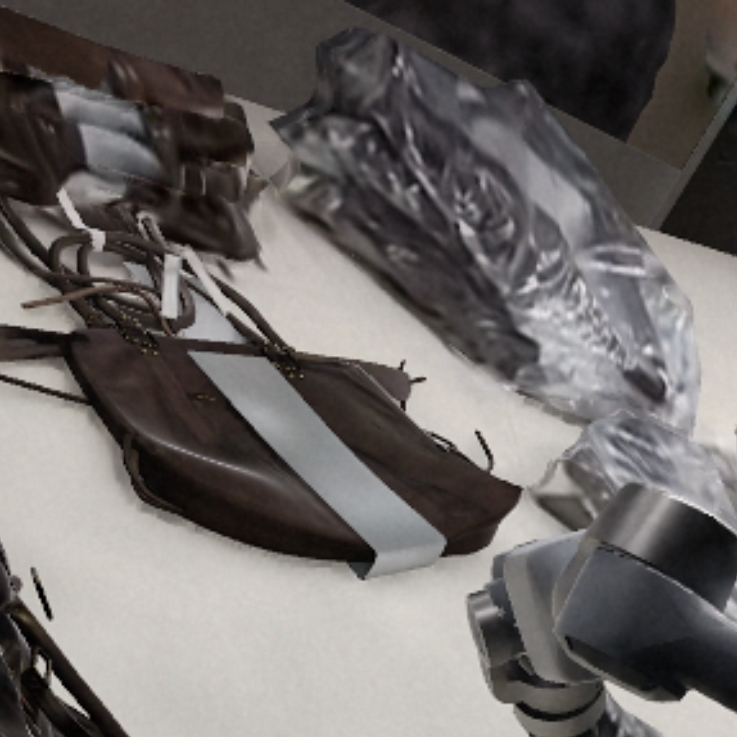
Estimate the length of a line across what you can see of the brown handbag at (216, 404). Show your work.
Physical span ≈ 49.6 cm
Edges: (59, 331), (495, 534)
Span in pixels = √((495 − 59)² + (534 − 331)²) = 481 px
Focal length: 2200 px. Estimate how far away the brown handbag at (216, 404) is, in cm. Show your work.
Distance from the camera = focal length × physical span / span in pixels = 2200 × 49.6 / 481 = 226.9 cm
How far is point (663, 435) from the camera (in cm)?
284.5
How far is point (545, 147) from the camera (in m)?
3.104
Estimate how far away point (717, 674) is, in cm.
125.5
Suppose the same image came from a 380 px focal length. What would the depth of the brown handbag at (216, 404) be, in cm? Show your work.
Distance from the camera = focal length × physical span / span in pixels = 380 × 49.6 / 481 = 39.2 cm
